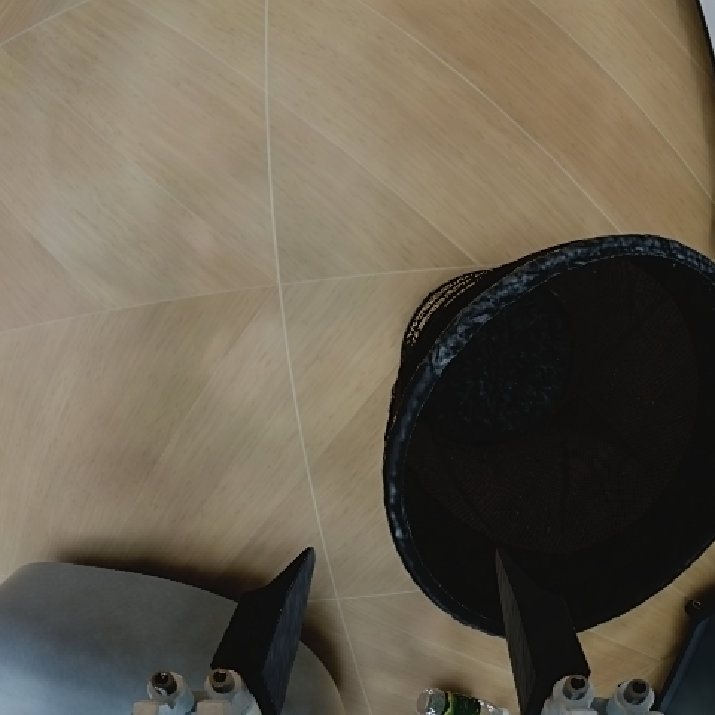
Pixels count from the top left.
1. Do we move right or left to line up with the black trash bin at (621, 465)?
(a) left
(b) right
(b)
2. Estimate how much forward motion is left before the fingertips draw level with the black trash bin at (621, 465).
(a) 54 mm
(b) 29 mm
(c) 181 mm
(d) 99 mm
(c)
3. Tell me the along-axis distance from the gripper's tips to the spot at (297, 54).
(a) 202 mm
(b) 297 mm
(b)
4. Tell the distance of the fingers tips to the spot at (472, 261).
(a) 339 mm
(b) 238 mm
(c) 688 mm
(d) 483 mm
(a)
